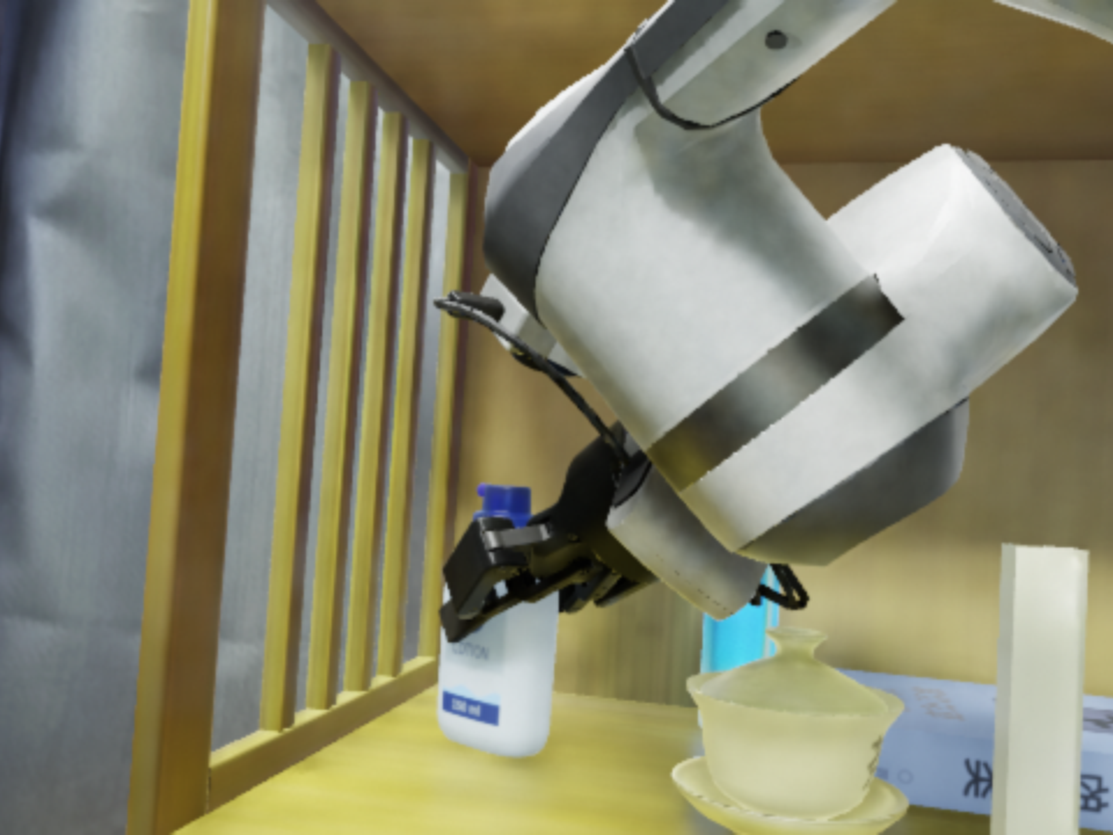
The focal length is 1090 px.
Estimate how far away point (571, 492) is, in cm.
51.2
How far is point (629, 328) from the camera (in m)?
0.341
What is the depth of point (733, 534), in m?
0.351
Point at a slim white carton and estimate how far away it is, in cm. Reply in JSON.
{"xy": [1023, 754], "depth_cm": 46.0}
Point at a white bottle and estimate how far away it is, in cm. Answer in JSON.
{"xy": [504, 655], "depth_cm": 57.4}
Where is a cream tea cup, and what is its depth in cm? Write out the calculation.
Position in the image: (826, 766)
Edges: (702, 738), (878, 756)
Apparent span = √((878 - 702)² + (756 - 738)²) = 177 px
Physical span ≈ 7.3 cm
Depth = focal length · physical span / apparent span = 1090 · 7.3 / 177 = 45.0 cm
